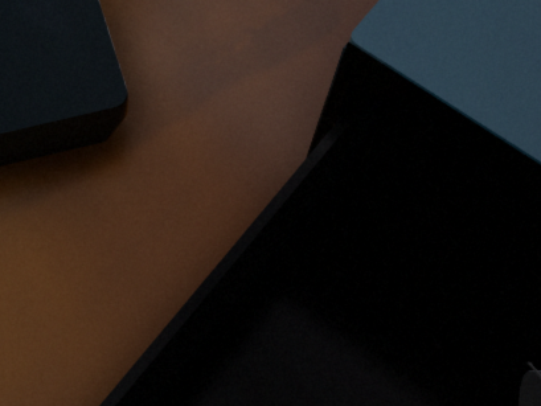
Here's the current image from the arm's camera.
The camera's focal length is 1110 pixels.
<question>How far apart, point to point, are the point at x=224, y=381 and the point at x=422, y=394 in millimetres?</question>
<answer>39 millimeters.</answer>
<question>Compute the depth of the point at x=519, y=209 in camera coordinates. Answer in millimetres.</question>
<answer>245 millimeters.</answer>
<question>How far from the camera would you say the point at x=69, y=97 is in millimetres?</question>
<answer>231 millimeters.</answer>
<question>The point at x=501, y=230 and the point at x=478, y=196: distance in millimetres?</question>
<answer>9 millimeters.</answer>
